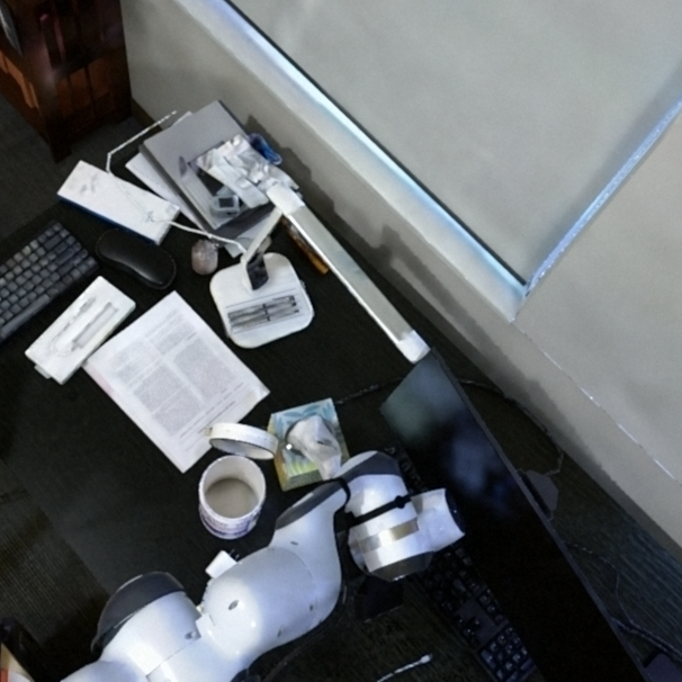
Which of these is closer to the viewer: the black monitor at (591, 647) or the black glasses case at (115, 254)?
black monitor
What's the black glasses case at (115, 254)'s width, in m?
0.07
Quick question, how long is the black glasses case at (115, 254), in m?
0.17
How far from the camera would you say the white desk lamp at (271, 268) is, in m?
1.74
Measure the straight-line distance from the black glasses case at (115, 254) to the white printed paper at (151, 375). Measure in m.
0.25
